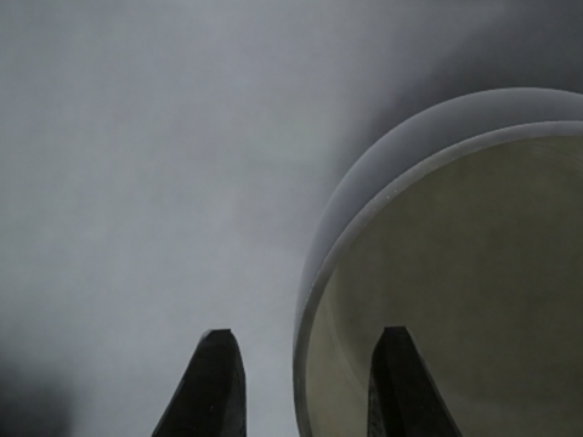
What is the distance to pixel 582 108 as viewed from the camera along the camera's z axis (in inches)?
4.63

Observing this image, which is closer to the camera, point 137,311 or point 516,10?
point 516,10

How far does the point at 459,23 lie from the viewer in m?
0.194

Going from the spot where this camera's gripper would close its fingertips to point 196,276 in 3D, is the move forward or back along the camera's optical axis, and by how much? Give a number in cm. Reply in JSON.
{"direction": "forward", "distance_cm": 9.1}

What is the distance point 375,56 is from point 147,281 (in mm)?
89

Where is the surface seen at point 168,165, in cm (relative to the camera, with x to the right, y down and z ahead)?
(-3.4, -1.5, 21.3)

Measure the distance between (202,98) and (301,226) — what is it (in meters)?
0.044

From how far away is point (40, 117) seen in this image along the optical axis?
21.9 cm

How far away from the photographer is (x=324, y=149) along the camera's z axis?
0.204m

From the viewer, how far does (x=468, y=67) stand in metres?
0.195

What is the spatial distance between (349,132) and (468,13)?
4.3cm

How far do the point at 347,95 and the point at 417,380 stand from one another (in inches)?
4.35

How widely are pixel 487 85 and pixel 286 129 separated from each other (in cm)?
5.4

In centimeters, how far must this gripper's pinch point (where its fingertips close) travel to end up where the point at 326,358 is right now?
4.7

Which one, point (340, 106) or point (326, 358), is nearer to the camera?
point (326, 358)

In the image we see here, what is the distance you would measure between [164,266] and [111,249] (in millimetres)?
16

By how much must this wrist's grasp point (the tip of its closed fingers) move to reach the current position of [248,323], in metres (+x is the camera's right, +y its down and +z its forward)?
(-0.015, 0.004, 0.090)

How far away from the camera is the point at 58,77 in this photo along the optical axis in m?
0.217

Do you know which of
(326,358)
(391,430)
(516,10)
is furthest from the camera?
(516,10)

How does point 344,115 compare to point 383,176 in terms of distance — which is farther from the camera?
point 344,115

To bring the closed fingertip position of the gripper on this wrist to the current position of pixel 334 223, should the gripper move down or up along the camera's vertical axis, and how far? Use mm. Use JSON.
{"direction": "up", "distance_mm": 24}

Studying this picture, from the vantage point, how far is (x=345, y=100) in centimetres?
20.2

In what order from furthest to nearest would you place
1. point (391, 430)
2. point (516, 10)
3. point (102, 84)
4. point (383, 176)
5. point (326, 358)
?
point (102, 84) → point (516, 10) → point (326, 358) → point (383, 176) → point (391, 430)

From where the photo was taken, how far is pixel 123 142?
21.5 centimetres

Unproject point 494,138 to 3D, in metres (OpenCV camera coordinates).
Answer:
(0.029, -0.011, 0.109)

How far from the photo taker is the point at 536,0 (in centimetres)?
19.0

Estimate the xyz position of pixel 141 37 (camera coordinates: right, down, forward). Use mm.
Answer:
(-41, -49, 211)
